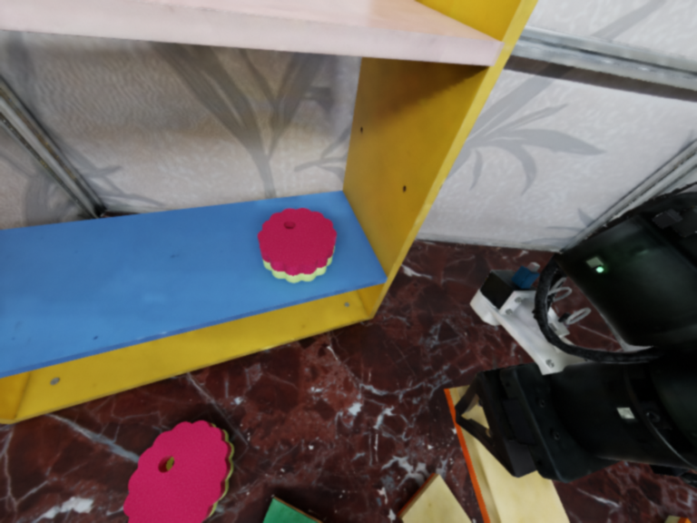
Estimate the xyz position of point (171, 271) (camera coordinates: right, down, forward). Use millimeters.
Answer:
(-224, 13, 318)

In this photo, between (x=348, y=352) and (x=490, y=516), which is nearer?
(x=490, y=516)

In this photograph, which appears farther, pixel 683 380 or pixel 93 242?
pixel 93 242

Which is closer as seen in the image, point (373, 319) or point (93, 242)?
point (93, 242)

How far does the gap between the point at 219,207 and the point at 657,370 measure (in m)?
0.474

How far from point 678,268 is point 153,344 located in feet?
1.765

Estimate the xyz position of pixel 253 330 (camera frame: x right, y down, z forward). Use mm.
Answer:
(-158, 114, 418)

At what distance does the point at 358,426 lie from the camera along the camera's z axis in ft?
1.205

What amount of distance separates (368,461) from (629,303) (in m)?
0.354

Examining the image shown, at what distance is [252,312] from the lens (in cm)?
30.4

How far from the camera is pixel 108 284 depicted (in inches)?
11.68

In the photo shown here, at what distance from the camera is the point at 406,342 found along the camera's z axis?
454mm

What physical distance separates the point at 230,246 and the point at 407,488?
40.7 centimetres

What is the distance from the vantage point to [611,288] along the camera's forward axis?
130mm

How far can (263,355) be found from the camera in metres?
0.408

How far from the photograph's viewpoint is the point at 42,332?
0.257m

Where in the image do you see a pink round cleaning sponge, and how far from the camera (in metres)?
(210, 454), 0.298 metres

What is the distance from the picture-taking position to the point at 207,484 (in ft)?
0.926
